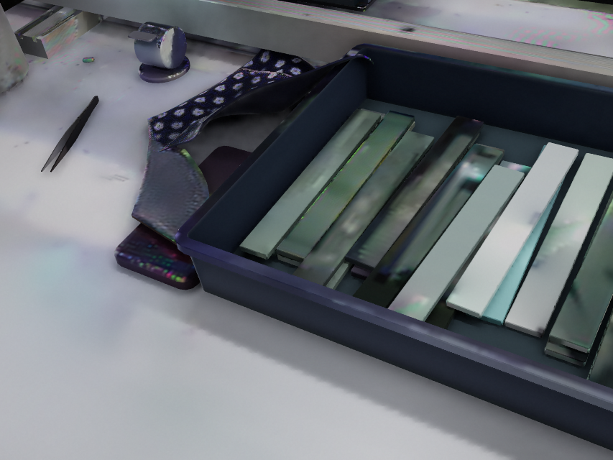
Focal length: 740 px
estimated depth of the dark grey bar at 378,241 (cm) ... 53.3
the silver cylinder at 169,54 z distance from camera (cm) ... 74.0
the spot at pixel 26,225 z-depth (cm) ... 60.7
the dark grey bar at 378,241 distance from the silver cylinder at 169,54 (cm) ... 33.6
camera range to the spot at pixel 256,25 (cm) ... 71.8
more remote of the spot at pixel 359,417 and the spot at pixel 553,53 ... spot at pixel 553,53
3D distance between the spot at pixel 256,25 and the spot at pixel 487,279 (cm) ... 36.2
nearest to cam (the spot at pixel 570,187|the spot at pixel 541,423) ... spot at pixel 541,423
